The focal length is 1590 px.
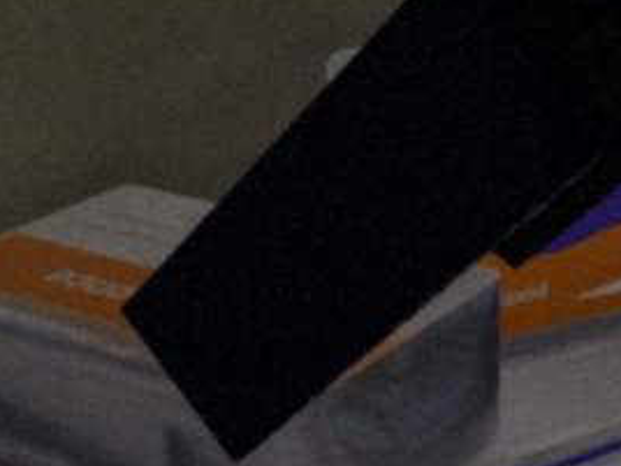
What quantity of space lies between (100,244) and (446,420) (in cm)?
7.0

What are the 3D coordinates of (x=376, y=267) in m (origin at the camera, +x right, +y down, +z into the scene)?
(0.008, 0.004, 0.190)

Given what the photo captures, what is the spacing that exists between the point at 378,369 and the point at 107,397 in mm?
44

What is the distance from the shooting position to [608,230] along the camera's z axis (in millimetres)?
325

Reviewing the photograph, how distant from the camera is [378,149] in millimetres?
184

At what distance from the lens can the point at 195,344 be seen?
0.214m

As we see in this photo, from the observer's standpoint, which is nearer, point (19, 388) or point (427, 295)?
point (427, 295)

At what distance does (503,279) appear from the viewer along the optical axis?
31.6 cm

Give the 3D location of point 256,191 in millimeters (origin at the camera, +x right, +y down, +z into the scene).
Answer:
(-7, -5, 197)

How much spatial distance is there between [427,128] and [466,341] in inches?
3.47

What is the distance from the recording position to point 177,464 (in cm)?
24.7

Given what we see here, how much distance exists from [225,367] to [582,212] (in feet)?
0.272

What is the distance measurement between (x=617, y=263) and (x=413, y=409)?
3.74 inches

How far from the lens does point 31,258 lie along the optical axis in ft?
0.906

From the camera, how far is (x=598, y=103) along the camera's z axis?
0.143 meters

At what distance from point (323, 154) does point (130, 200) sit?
0.392ft

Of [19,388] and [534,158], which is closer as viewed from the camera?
[534,158]

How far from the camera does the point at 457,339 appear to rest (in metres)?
0.257

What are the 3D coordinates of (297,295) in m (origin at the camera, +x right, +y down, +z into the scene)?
(-0.002, 0.008, 0.199)

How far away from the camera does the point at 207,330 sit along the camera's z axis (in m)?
0.211
